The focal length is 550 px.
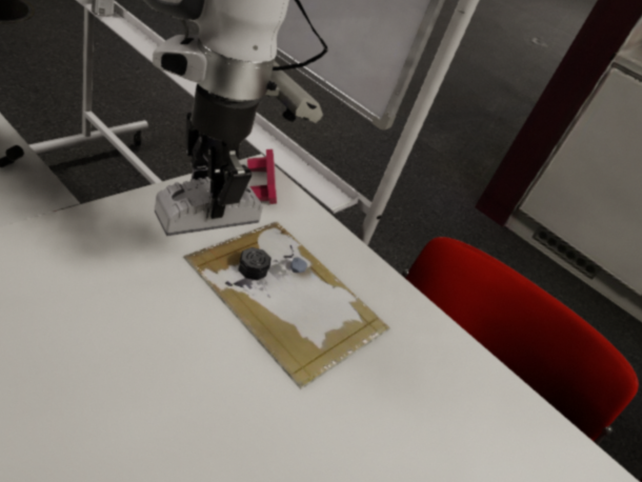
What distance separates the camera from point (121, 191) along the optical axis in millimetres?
2102

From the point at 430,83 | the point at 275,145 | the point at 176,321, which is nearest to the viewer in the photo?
the point at 176,321

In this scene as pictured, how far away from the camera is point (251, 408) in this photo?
2.407ft

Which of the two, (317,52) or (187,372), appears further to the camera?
(317,52)

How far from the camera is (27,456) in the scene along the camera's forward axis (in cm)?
60.8

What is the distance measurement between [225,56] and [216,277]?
0.411m

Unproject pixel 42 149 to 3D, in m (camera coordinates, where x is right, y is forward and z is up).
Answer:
(-1.037, 1.988, 0.339)

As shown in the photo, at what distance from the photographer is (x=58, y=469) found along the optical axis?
608 millimetres

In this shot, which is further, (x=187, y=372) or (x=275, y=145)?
(x=275, y=145)

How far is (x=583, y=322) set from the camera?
102.1 cm

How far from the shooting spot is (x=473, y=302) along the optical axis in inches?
44.45

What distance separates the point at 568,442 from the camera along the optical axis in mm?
849

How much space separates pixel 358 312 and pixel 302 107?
40.0cm

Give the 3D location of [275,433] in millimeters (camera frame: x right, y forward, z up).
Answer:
(-60, 718, -249)

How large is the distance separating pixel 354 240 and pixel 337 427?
405mm

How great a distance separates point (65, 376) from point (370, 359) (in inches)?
17.12

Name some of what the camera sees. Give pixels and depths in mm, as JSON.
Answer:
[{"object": "brown board", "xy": [281, 308], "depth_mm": 875}, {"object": "red bracket", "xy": [255, 166], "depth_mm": 1127}, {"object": "black octagonal container", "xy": [257, 265], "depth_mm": 892}]

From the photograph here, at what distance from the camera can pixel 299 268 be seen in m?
0.930
